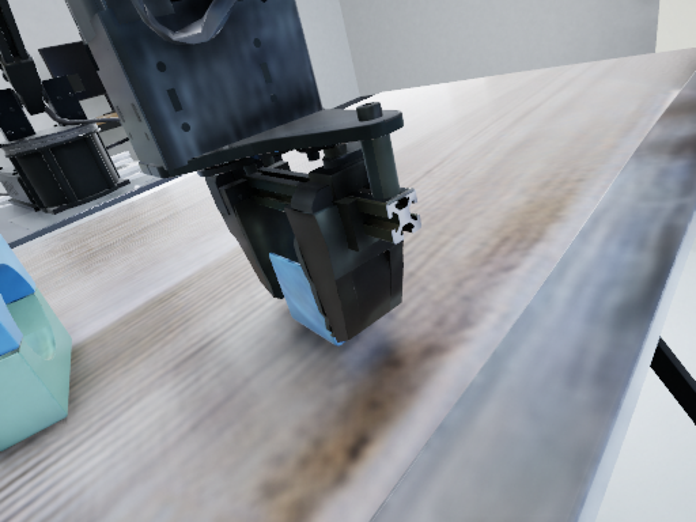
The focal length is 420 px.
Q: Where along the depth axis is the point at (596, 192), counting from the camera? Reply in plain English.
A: As far as I can tell, the point at (596, 192) is 20 centimeters from the camera.
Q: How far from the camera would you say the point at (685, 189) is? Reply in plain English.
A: From the lens, the point at (685, 189) is about 17 centimeters away.
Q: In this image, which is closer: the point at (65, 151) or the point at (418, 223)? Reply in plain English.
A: Out of the point at (65, 151) and the point at (418, 223), closest to the camera is the point at (418, 223).
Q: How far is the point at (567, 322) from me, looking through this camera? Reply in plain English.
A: The scene depth at the point at (567, 322) is 12 centimeters.
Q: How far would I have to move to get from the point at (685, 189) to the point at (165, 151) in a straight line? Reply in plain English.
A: Taking depth into account, the point at (685, 189) and the point at (165, 151) are 19 centimeters apart.
